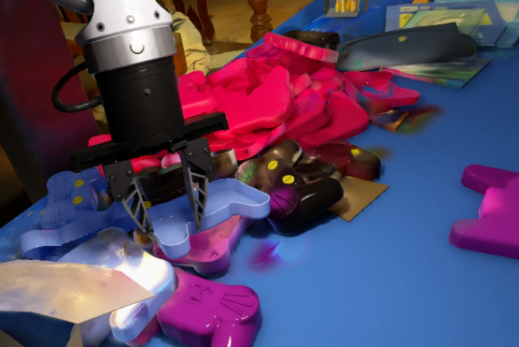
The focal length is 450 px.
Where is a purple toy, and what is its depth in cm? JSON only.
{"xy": [213, 328], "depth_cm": 38.9}
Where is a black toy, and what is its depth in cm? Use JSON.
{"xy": [296, 194], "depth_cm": 48.3}
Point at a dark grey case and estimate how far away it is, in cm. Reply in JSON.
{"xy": [455, 43], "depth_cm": 74.6}
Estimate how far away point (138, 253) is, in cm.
44.0
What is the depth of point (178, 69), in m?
0.92
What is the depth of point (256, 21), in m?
1.41
